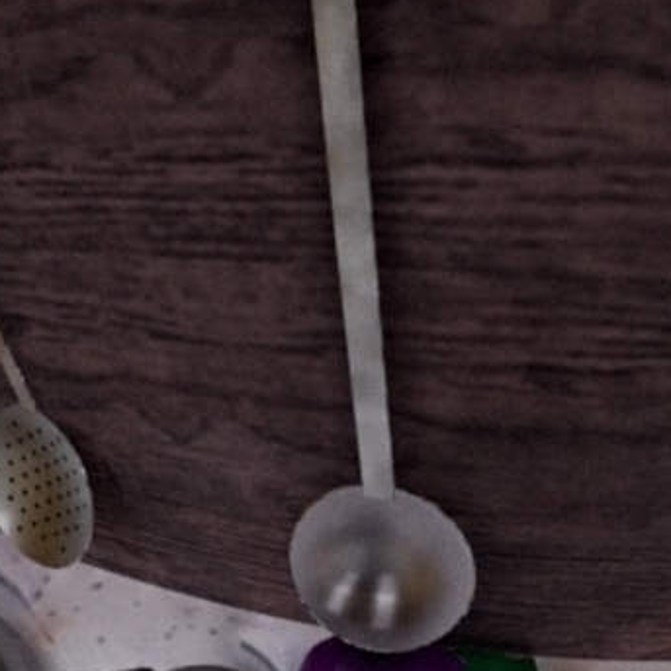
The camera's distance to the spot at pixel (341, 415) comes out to 16.0 centimeters.
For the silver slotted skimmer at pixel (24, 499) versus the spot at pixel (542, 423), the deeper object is the silver slotted skimmer at pixel (24, 499).
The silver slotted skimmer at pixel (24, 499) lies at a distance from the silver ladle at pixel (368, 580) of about 12.1 centimeters.
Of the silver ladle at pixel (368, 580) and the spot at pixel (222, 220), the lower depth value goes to the spot at pixel (222, 220).
